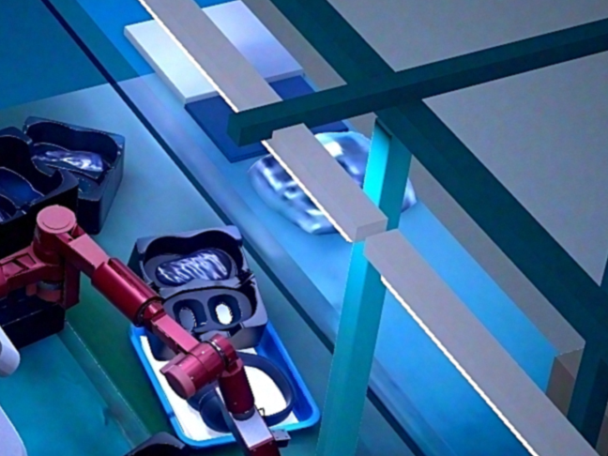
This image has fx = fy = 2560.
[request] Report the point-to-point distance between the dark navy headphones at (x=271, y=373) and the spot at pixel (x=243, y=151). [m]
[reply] 0.63
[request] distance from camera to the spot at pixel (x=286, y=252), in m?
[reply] 4.74
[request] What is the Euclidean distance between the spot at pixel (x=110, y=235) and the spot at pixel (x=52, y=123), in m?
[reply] 0.27
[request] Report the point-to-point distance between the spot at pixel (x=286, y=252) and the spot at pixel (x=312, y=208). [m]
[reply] 0.11
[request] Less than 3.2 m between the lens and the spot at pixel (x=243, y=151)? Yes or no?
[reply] no
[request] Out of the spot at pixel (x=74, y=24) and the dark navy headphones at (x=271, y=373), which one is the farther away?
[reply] spot at pixel (x=74, y=24)
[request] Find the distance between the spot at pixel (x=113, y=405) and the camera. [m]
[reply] 4.37
